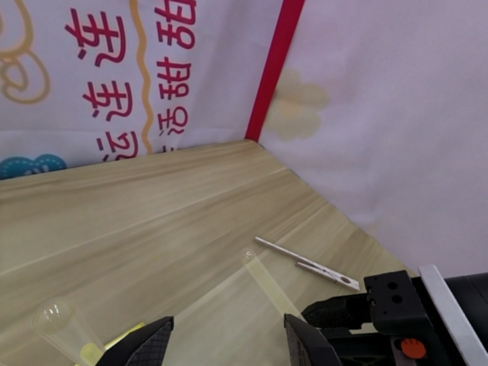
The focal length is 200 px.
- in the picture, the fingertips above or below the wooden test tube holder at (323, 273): Below.
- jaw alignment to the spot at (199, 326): Left 0.046 metres, down 0.122 metres.
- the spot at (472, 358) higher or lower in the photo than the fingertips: Lower.
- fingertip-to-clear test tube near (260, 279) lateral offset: Right 0.018 metres.
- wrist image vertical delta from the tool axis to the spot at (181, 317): Down 0.113 metres.
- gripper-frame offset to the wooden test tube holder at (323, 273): Right 0.132 metres, down 0.109 metres, forward 0.229 metres.
